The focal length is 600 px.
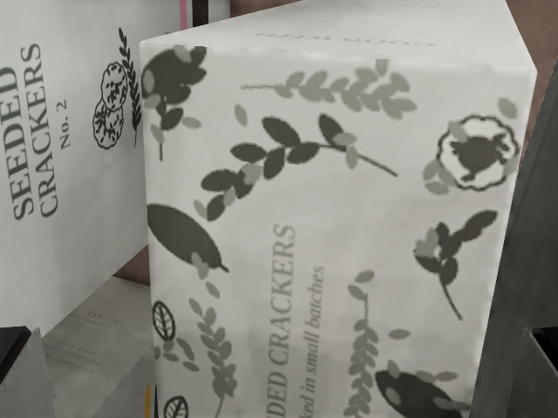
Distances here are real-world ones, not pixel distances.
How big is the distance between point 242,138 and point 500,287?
318mm

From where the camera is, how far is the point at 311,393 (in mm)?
121

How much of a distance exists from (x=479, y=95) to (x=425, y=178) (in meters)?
0.016

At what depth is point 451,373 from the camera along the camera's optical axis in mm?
111

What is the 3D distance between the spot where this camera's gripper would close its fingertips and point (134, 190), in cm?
10.7

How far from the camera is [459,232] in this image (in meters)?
0.100

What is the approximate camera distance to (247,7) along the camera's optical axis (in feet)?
0.894

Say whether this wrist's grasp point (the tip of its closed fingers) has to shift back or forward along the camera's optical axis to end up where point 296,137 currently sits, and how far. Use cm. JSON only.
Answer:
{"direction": "back", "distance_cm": 2.5}

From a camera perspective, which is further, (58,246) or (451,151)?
(58,246)

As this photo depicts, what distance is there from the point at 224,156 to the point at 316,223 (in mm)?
20

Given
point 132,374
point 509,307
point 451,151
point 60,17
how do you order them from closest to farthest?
point 451,151, point 60,17, point 132,374, point 509,307

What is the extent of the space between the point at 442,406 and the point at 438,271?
29 millimetres

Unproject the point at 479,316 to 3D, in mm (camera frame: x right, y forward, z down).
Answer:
(35, 105, 19)

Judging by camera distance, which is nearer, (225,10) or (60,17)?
(60,17)

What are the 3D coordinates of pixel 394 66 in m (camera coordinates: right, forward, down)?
(0.018, 0.093, -0.022)

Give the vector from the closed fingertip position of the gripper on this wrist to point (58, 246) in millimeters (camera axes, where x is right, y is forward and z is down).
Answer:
(-65, 48, -19)

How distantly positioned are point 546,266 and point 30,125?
0.316m

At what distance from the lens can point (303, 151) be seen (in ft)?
0.338

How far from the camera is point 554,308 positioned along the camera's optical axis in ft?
1.233

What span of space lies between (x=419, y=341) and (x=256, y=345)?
1.27 inches

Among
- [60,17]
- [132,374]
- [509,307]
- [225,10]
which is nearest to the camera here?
[60,17]

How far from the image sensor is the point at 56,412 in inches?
10.16

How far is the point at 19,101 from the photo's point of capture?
0.492 feet

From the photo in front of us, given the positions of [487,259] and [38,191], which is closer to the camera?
[487,259]

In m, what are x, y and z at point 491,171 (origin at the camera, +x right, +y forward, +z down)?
(0.033, 0.095, -0.006)

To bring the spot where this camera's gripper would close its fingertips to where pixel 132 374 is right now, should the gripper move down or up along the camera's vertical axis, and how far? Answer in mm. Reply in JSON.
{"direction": "down", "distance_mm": 50}

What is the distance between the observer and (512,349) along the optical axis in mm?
395
